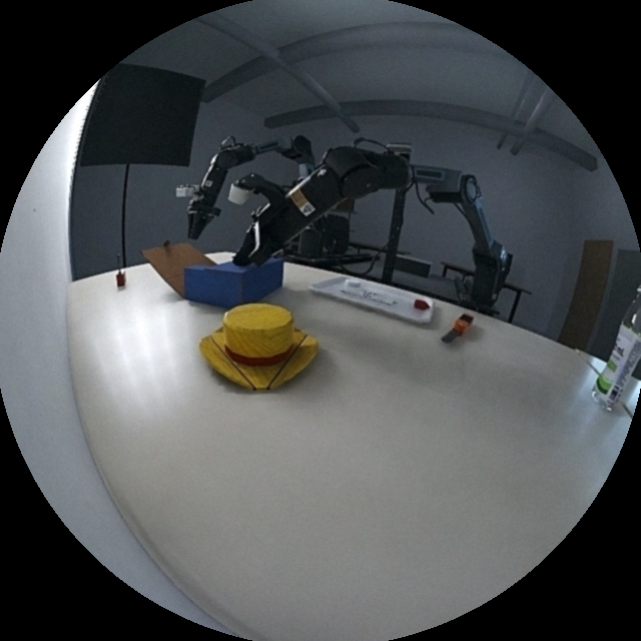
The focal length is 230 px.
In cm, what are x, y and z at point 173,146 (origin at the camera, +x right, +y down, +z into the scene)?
(-96.4, -114.2, 94.3)

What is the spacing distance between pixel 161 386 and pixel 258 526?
0.145 m

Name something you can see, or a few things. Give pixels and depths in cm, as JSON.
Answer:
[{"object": "white tray", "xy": [325, 285], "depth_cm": 51.7}, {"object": "saw", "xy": [458, 328], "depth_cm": 34.7}, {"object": "hat", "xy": [256, 336], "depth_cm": 19.6}]

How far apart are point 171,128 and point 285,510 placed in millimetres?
1839

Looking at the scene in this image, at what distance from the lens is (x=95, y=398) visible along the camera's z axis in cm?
12.0

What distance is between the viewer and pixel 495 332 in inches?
15.74

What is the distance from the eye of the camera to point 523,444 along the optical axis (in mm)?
127

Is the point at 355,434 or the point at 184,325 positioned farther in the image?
the point at 184,325

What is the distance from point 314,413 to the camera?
6.62 inches

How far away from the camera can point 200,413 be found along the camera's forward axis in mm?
146

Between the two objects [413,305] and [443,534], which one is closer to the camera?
[443,534]

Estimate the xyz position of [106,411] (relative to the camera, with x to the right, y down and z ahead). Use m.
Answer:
(-0.175, 0.074, 0.114)

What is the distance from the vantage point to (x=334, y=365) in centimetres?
23.5

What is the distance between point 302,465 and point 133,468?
0.114 m

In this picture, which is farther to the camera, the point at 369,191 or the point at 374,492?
the point at 369,191

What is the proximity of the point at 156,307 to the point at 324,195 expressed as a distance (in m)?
0.313

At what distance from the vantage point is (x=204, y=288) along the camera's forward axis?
0.334 metres

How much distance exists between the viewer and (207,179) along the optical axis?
0.465m
